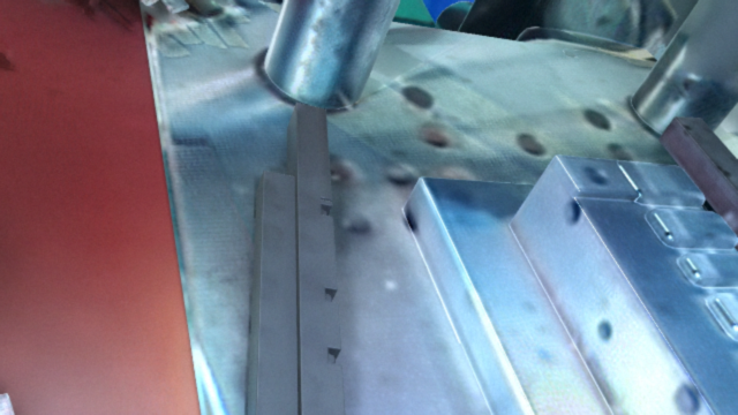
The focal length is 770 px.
What's the z-distance of the grey metal bar at (x=295, y=229) from the camera?
Answer: It's roughly 23.5 centimeters from the lens.
If I'm looking through this camera, how far away is the spot at (x=295, y=331)?
Answer: That's 20.8 centimeters.
the depth at the spot at (x=627, y=414)?
Answer: Close to 21.3 centimeters.
If I'm looking through this camera, how far away is the spot at (x=162, y=369)?
Answer: 19.5 centimeters from the camera.
Can you tell how far the spot at (x=503, y=387) is from the camera?
Answer: 22.1 centimeters from the camera.
Tell me the distance between the camera and the spot at (x=19, y=10).
Answer: Looks like 28.0 centimeters.
Measure how far the spot at (x=595, y=391) and the spot at (x=663, y=376) are from each other.
Answer: They're about 2.5 centimeters apart.
